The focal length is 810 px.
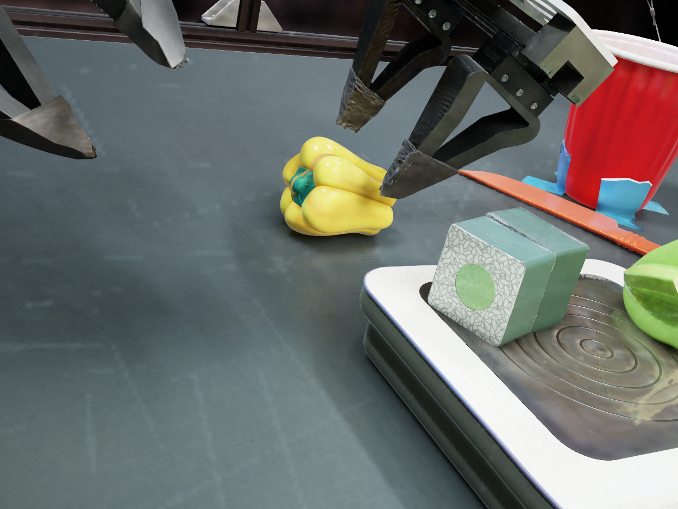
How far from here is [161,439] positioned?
10.86 inches

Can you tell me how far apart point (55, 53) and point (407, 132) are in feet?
0.944

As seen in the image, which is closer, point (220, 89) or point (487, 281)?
point (487, 281)

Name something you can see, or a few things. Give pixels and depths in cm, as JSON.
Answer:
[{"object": "green block", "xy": [567, 273], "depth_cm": 31.9}, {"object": "orange knife", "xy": [513, 187], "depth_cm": 57.9}]

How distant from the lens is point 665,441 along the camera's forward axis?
276 millimetres

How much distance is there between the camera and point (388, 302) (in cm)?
32.3

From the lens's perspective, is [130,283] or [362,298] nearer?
[362,298]

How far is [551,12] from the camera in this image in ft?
1.193

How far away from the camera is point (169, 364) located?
31.4 cm

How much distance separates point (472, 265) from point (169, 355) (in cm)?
12.3

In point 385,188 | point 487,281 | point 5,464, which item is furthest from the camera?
point 385,188

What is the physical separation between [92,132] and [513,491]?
366mm

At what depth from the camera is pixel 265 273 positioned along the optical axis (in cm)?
39.5

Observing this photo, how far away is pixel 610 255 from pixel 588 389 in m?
0.234

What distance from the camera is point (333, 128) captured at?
0.624 m

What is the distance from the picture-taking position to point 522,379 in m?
0.292

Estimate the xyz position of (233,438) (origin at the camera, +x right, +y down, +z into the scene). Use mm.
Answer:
(-37, 64, 284)

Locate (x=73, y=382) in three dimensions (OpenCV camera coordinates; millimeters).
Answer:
(-96, 46, 293)
